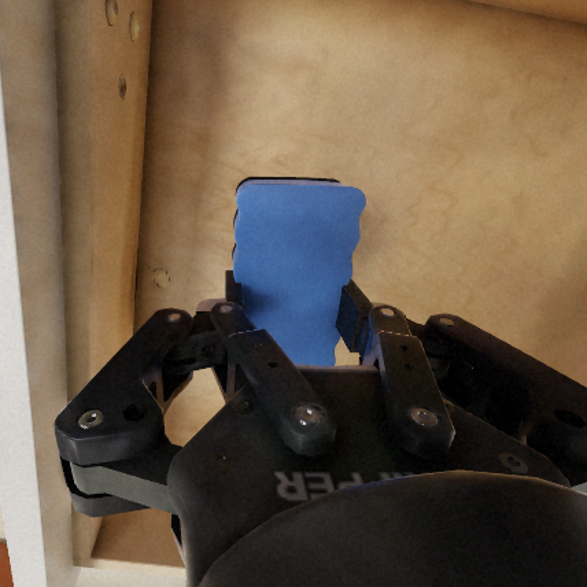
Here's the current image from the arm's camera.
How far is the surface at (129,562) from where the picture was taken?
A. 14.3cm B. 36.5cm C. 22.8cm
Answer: C.
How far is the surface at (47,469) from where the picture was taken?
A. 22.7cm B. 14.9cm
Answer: B.
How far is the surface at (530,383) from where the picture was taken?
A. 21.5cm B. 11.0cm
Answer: B.
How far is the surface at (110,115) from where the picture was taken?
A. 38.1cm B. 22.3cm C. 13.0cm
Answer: C.
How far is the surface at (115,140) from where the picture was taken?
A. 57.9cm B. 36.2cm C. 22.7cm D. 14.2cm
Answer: D.
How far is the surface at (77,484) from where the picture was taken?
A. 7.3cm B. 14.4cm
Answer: A.
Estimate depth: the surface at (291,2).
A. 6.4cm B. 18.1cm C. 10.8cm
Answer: B.
